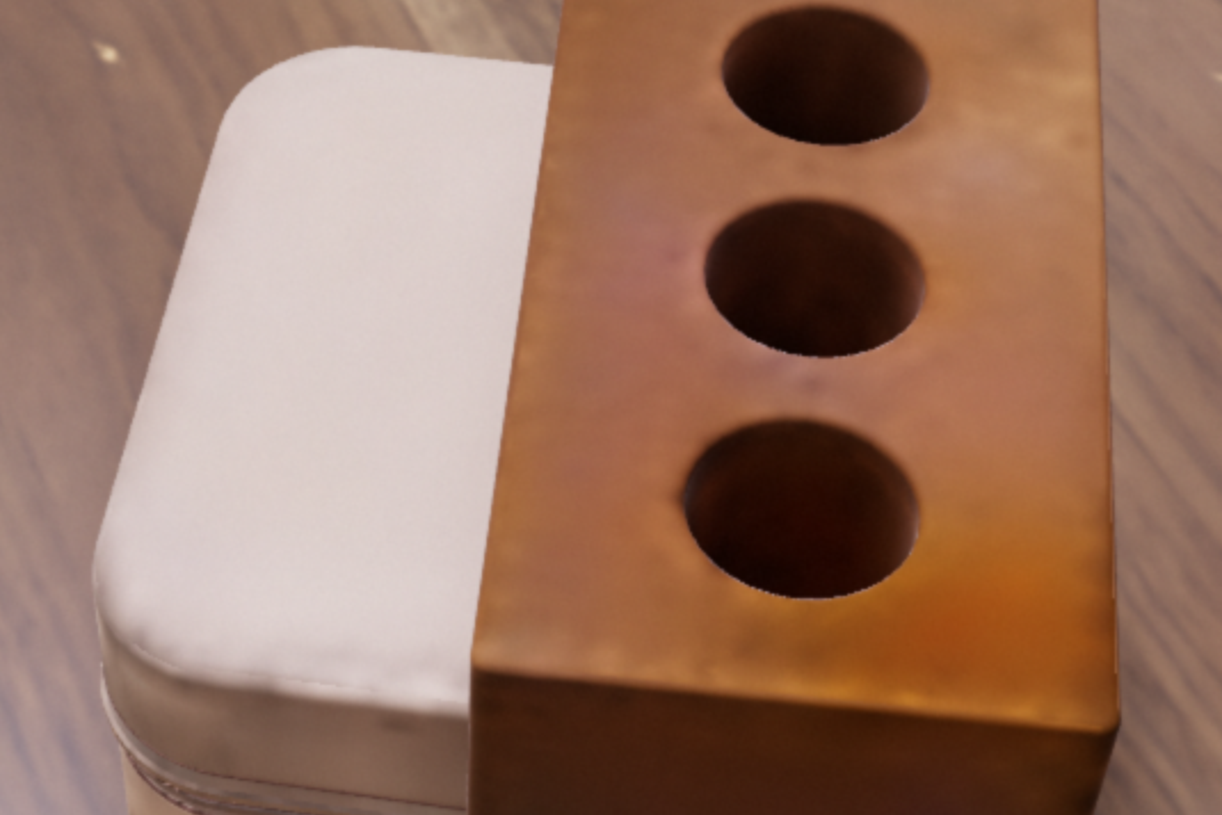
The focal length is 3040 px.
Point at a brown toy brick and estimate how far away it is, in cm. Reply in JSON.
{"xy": [871, 715], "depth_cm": 25.5}
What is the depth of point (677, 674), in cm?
25.7
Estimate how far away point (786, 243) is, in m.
0.299
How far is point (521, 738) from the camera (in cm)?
26.5
